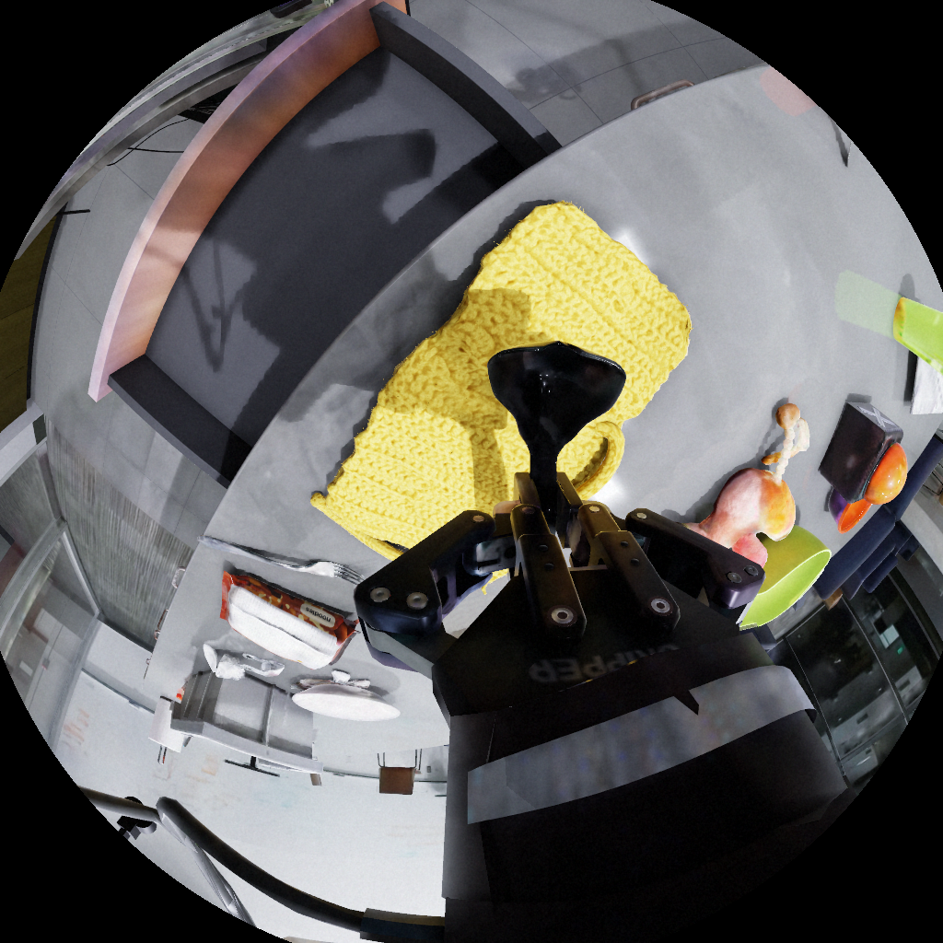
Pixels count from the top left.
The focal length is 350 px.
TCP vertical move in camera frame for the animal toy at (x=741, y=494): down
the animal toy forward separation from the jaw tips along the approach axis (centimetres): 8.8
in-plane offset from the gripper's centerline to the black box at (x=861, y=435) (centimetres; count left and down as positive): (-44.1, -2.8)
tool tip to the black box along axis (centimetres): 7.4
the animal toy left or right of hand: right
